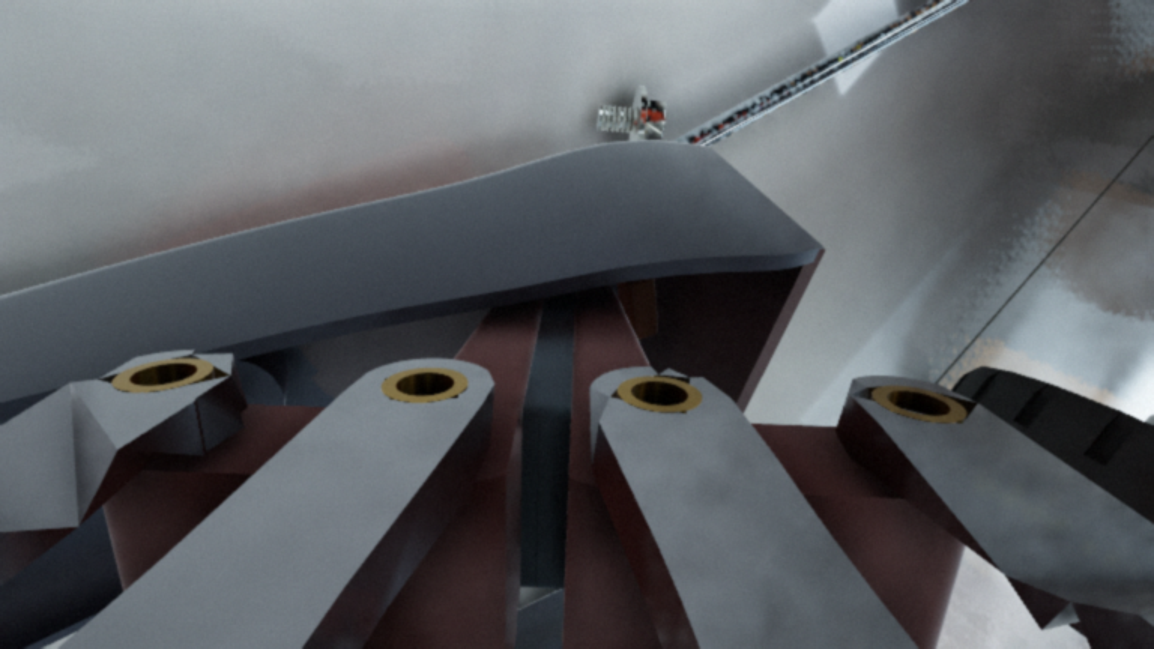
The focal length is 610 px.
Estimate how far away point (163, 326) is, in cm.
7.2
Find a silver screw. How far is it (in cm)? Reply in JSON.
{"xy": [642, 114], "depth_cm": 13.5}
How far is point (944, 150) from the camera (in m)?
0.222
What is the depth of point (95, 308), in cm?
7.8
